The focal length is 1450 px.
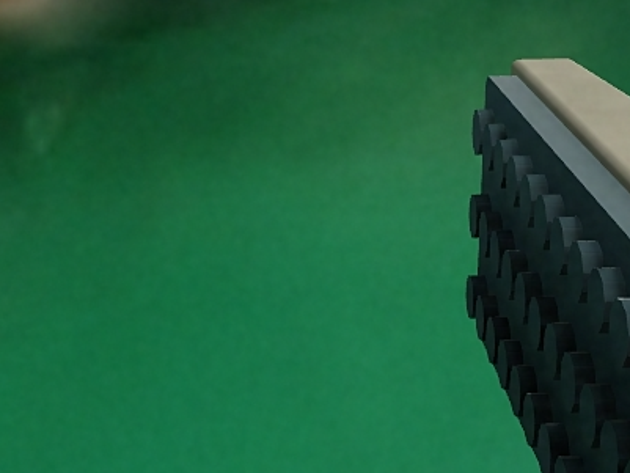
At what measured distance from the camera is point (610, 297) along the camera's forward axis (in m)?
0.067

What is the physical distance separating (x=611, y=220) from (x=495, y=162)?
0.024 meters

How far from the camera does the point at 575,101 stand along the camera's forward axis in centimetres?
8.9

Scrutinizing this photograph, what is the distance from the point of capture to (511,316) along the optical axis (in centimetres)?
9.4

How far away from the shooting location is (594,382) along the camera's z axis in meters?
0.073

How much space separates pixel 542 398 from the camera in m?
0.083

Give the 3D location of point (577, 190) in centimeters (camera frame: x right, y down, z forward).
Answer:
(1.4, -0.2, 7.6)

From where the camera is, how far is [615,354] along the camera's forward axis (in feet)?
0.215

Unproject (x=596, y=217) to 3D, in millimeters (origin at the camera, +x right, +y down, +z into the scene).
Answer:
(14, -1, 72)

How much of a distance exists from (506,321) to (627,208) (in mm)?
25

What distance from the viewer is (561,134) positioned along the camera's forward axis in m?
0.085

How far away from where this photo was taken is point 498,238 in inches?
3.64

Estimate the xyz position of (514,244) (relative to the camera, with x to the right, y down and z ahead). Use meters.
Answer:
(0.013, 0.001, 0.092)

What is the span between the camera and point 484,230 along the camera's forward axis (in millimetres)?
97
